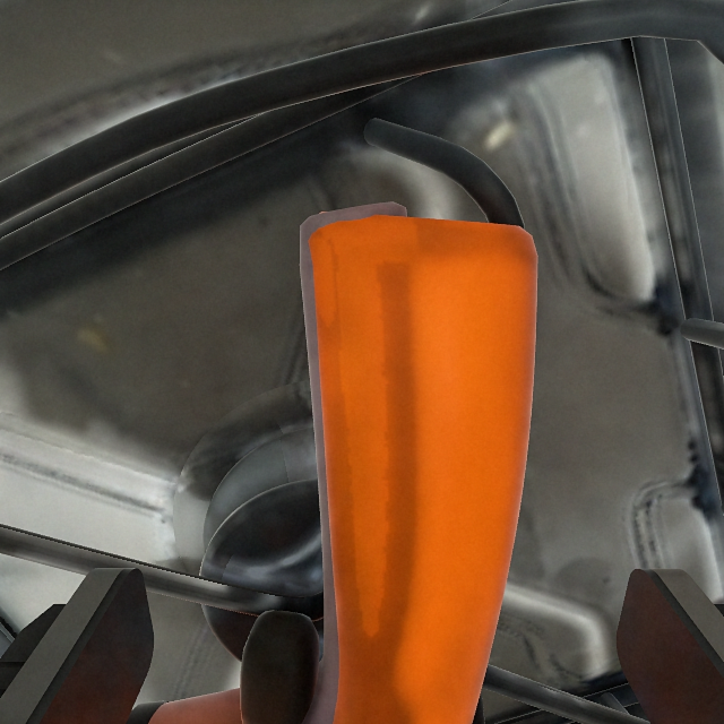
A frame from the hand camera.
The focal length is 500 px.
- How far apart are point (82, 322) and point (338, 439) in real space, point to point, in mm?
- ~94 millimeters
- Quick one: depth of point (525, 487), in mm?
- ~152 millimeters
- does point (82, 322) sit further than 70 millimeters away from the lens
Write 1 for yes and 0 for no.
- 1
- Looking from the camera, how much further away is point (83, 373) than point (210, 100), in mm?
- ~56 millimeters
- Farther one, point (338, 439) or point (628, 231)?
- Point (628, 231)
